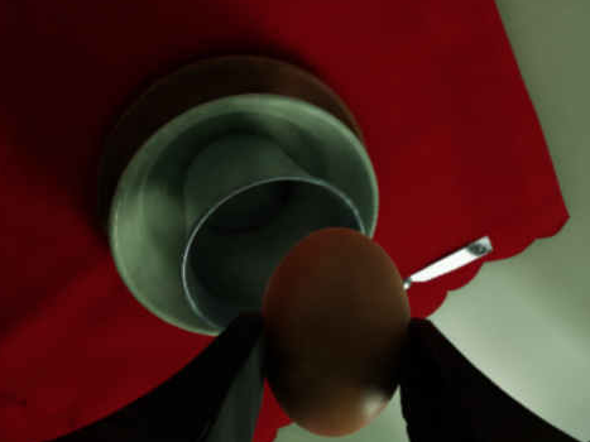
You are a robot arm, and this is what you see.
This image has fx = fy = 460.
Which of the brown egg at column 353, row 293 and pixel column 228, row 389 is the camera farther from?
The brown egg at column 353, row 293.

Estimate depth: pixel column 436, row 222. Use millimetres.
322 mm.

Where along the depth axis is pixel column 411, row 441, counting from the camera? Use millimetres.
109 mm.

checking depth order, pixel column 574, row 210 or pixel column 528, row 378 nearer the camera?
Pixel column 574, row 210.

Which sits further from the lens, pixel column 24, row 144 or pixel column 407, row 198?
Pixel column 407, row 198.

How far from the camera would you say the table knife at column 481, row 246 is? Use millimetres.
345 mm.

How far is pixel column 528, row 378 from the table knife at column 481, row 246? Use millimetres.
216 mm.

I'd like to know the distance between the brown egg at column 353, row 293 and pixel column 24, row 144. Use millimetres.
187 mm.

